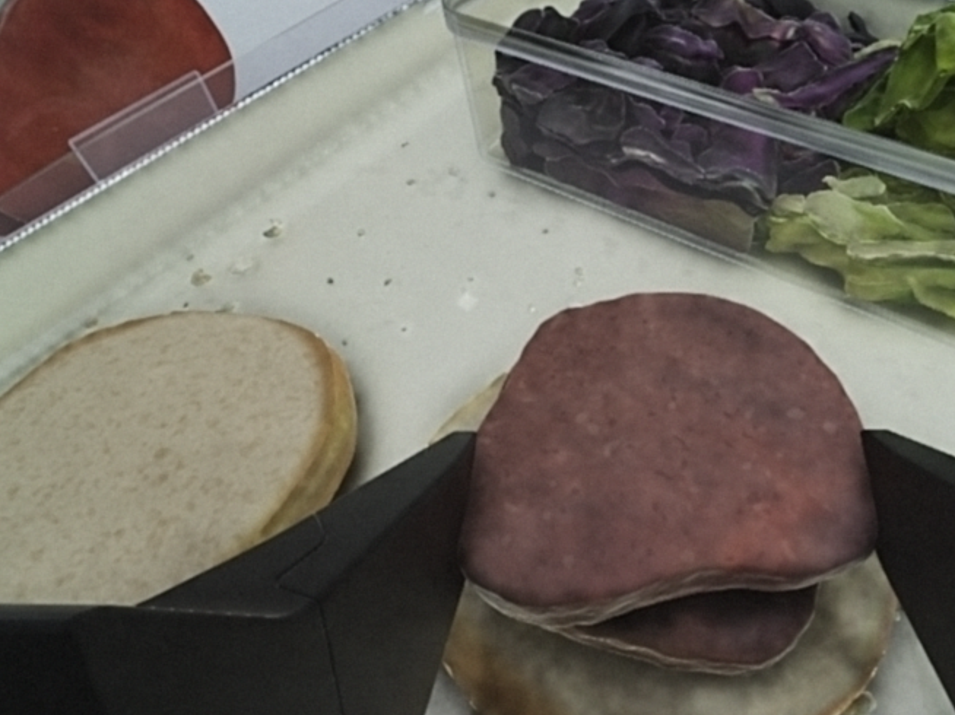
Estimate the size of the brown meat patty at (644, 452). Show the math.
True span ≈ 6.2 cm
Endpoints: (470, 482), (859, 416)
Span in the image = √((859 − 470)² + (482 − 416)²) = 395 px
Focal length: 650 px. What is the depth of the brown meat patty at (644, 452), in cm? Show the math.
Distance from the camera = focal length × true span / span in the image = 650 × 6.2 / 395 = 10.2 cm
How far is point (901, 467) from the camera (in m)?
0.088
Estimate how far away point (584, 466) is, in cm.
9.9
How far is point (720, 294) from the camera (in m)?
0.181
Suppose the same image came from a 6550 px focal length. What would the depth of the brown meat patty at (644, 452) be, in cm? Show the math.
Distance from the camera = focal length × true span / span in the image = 6550 × 6.2 / 395 = 102.8 cm
